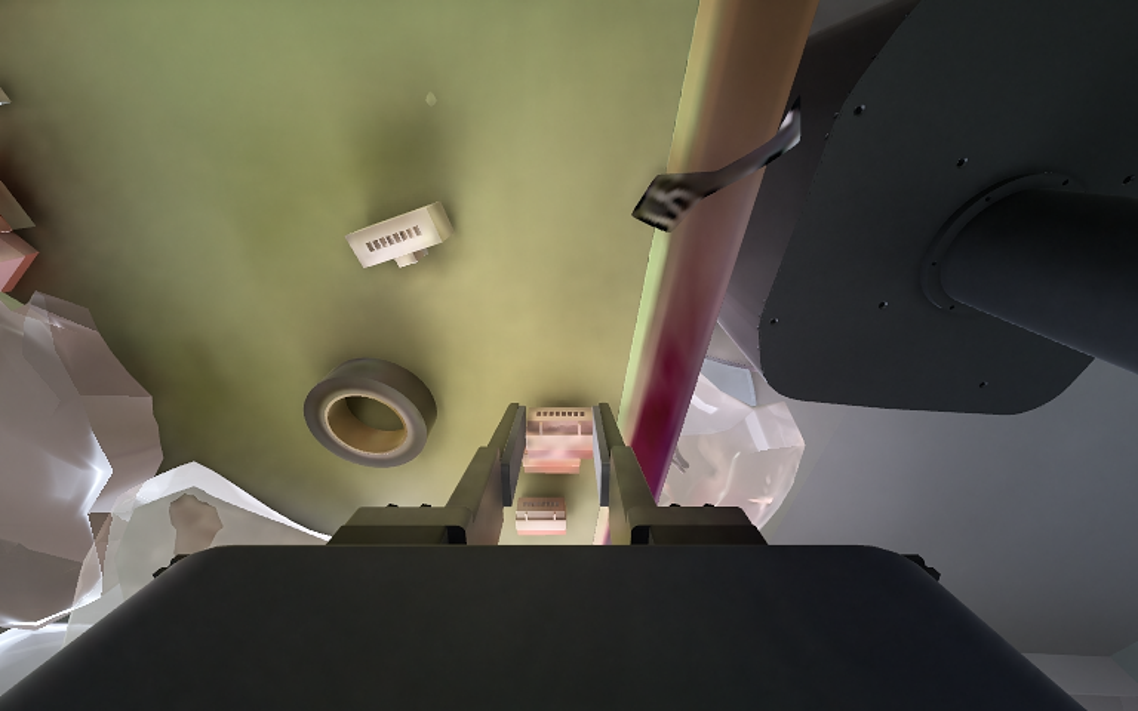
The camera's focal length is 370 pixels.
I'm about to grab the dark grey tape roll at (403, 388). How wide is it? Answer in millimeters. Leave out the unit.
55
Width of the connector housing at (569, 440) please. Answer in millimeters. Leave out the unit.
29
Could you work out the distance between the white housing at (433, 230) and the connector housing at (569, 440)? Answer in millimeters. Leave out the unit.
102
how long the white housing at (433, 230) in real life
Answer in millimeters. Leave out the unit.
37
What distance is the dark grey tape roll at (403, 388) from the camera at? Answer in millimeters. Leave out the unit.
175
